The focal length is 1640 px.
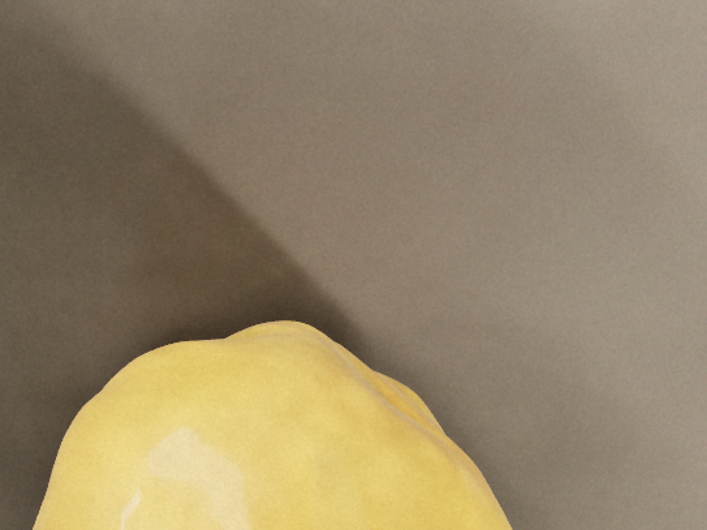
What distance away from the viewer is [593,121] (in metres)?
0.190

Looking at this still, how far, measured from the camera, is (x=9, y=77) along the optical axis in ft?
0.604

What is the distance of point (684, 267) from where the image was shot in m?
0.203

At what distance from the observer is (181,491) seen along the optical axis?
0.161 m

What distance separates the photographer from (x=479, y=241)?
199mm

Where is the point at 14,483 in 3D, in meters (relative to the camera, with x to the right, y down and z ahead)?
(-0.046, 0.029, 0.218)

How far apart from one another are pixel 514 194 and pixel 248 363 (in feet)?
0.144

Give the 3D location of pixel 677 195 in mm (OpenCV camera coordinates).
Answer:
(38, -8, 197)

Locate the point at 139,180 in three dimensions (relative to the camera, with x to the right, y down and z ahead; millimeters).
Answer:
(-25, -10, 192)

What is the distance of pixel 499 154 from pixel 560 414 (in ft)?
0.134

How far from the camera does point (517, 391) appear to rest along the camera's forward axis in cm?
21.3

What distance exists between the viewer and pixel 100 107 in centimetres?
18.7

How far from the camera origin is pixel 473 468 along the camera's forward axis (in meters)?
0.184

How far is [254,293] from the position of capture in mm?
202
